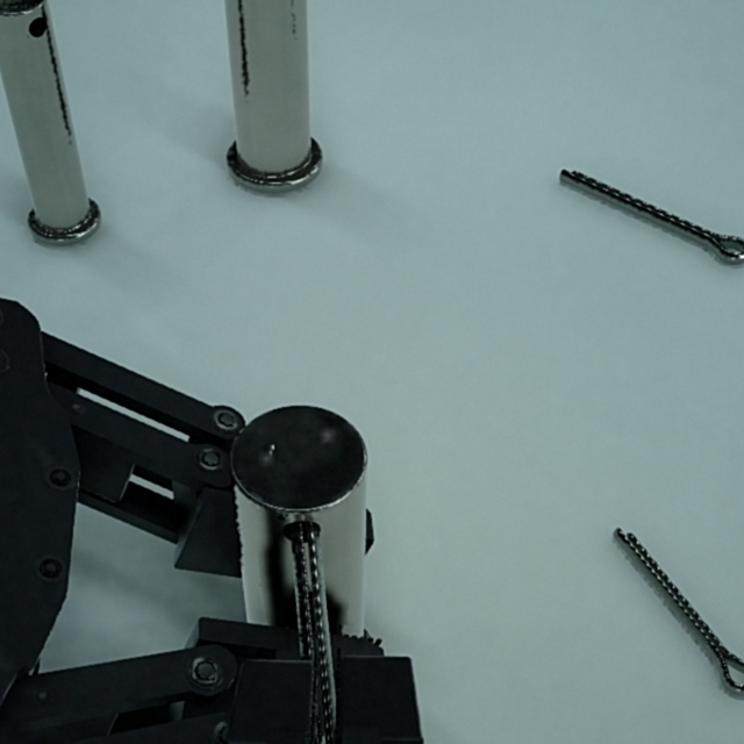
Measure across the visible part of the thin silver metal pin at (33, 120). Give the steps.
Real span: about 1.3 cm
Edge pixels: (12, 125), (70, 114)
Span in pixels = sqrt((70 - 12)^2 + (125 - 114)^2) = 59 px
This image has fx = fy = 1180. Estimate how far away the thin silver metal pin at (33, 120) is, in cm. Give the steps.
Depth = focal length * real span / span in pixels = 1180 * 1.3 / 59 = 26.0 cm
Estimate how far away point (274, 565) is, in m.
0.169
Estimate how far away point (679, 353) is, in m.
0.268
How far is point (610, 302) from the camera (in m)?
0.279
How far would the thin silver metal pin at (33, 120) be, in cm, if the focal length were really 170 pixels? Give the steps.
Depth = focal length * real span / span in pixels = 170 * 1.3 / 59 = 3.7 cm
